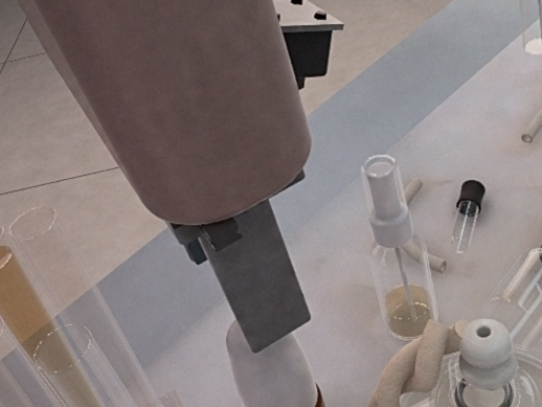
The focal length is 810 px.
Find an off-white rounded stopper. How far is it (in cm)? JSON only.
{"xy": [492, 355], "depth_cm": 28.0}
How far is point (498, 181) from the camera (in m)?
0.507
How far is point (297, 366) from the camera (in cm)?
30.6
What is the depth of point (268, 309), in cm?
26.1
